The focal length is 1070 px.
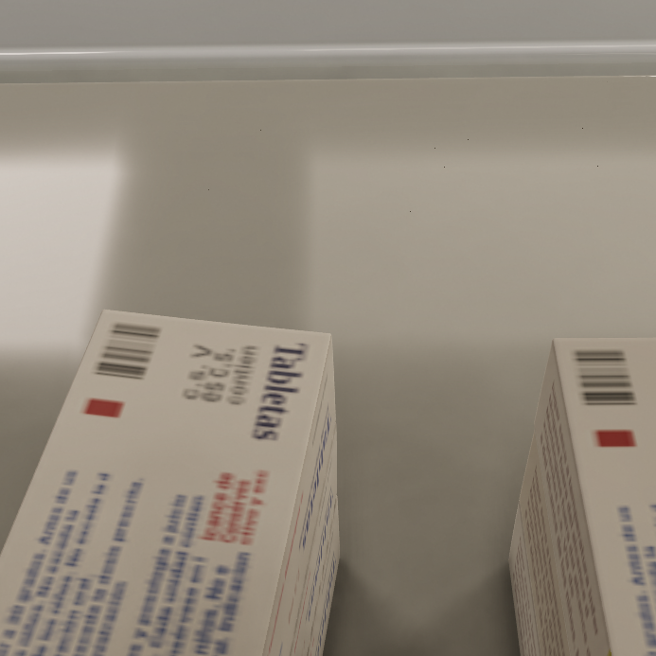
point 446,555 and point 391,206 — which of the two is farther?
point 391,206

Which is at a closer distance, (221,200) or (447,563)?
(447,563)

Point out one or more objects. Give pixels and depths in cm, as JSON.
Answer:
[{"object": "carton", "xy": [170, 588], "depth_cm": 15.8}]

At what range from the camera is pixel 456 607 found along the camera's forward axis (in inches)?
9.42

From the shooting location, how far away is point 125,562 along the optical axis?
16.1cm

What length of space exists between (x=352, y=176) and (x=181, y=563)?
0.20 meters

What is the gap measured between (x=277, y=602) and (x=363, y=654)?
81 millimetres

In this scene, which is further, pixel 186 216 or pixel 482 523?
pixel 186 216

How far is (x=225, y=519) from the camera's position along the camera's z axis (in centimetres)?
16.5

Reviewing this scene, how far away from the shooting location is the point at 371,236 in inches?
12.58

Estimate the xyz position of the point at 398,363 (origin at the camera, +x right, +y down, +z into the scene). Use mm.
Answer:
(19, 9, 286)

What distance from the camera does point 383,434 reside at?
271 mm

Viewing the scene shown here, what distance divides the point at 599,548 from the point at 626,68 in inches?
10.54

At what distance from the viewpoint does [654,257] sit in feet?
1.02

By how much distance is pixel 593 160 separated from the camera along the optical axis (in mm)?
341

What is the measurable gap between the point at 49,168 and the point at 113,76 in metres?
0.06

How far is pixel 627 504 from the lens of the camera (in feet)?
0.54

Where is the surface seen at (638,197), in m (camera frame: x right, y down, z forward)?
(0.097, -0.041, 0.328)
